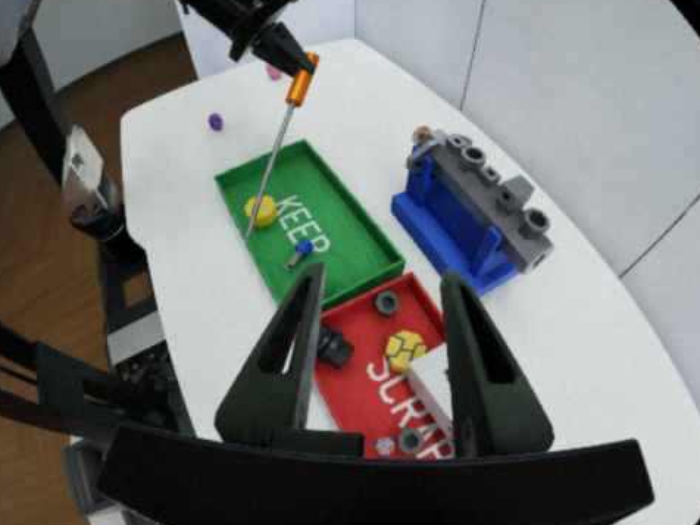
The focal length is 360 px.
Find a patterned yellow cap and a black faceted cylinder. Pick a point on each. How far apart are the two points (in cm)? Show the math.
Patterned yellow cap: at (400, 356), depth: about 33.5 cm
Black faceted cylinder: at (338, 346), depth: about 33.6 cm
Offset in the image plane: about 6.1 cm
Depth offset = 33.6 - 33.5 = 0.1 cm
Straight-line distance = sqrt(offset in the image plane^2 + depth offset^2) = sqrt(6.1^2 + 0.1^2) = 6.1 cm
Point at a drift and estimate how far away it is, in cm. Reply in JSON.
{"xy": [300, 81], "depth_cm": 34.8}
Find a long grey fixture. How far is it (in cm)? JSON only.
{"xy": [461, 163], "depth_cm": 33.2}
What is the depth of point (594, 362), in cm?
35.1
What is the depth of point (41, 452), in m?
0.937
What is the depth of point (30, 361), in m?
0.229
